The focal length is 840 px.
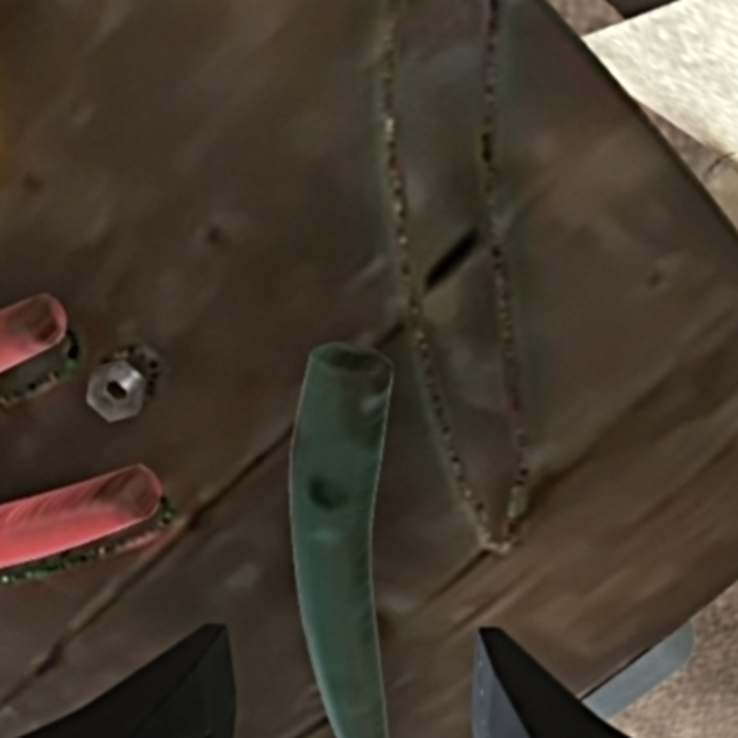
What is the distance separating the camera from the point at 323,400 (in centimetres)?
15.2

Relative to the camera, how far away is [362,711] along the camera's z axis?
176 millimetres

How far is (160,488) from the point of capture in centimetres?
16.5

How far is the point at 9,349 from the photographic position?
0.481 ft

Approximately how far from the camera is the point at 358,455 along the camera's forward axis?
15.5cm

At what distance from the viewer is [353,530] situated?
0.16 m

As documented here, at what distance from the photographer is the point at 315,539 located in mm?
161
